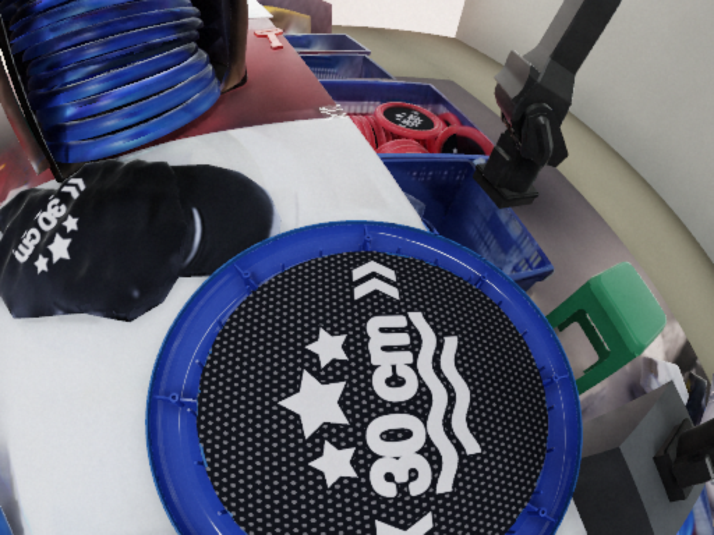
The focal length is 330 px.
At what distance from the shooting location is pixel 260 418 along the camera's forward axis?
0.173 m

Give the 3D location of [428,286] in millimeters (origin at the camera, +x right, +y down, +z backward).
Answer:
(55, 14, -248)

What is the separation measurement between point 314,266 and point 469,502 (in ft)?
0.634

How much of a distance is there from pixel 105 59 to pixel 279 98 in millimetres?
268

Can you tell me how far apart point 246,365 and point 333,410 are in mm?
60

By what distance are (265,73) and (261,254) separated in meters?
0.445

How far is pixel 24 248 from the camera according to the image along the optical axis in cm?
21.0

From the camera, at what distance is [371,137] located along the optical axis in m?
1.290

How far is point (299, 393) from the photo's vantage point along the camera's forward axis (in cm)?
18.6

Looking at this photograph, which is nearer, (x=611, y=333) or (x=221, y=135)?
(x=221, y=135)

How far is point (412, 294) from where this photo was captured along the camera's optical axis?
0.791 ft

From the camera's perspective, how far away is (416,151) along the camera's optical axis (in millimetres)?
1239

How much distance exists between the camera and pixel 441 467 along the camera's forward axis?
0.167 meters

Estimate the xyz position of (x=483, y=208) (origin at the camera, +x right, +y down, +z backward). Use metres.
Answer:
(0.386, -0.181, -0.954)

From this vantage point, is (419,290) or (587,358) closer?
(419,290)

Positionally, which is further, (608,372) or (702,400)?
(702,400)

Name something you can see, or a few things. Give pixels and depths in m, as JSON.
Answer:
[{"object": "green plastic stool", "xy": [632, 314], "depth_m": 0.670}, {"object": "blue ring", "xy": [133, 9], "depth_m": 0.245}]

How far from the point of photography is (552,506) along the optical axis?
15.9cm
